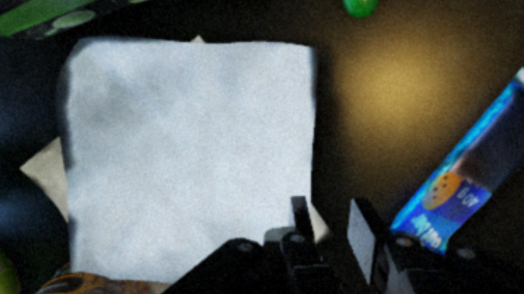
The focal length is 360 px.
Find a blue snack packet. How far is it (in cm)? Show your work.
Location: (505, 144)
Edge pixels: (456, 144), (502, 183)
Size in pixels = √((502 − 456)² + (183 − 144)²) = 60 px
True size ≈ 4.1 cm
Distance = focal length × true size / size in pixels = 360 × 4.1 / 60 = 24.6 cm
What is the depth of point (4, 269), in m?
0.270
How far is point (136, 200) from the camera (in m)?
0.252
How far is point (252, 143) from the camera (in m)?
0.242
